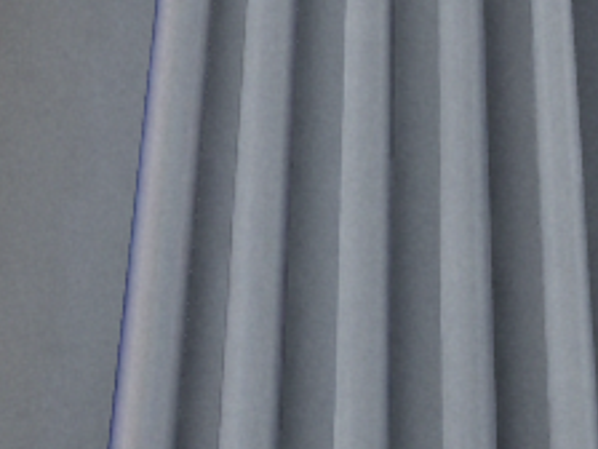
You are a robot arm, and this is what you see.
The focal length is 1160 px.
**Question:** Distance of point x=118, y=167 from camera < 90 mm? Answer yes or no.
**Answer:** No

**Question:** What distance separates point x=49, y=118 from the camera? In mm, please. Just the number.
**Answer:** 236

**Question:** Find the real distance, not the image one, between point x=100, y=303 and point x=180, y=52. In mm, please. Just the number.
**Answer:** 53

**Question:** I want to know how far point x=572, y=20 is from the camera. In mm, please. Just the number.
**Answer:** 236

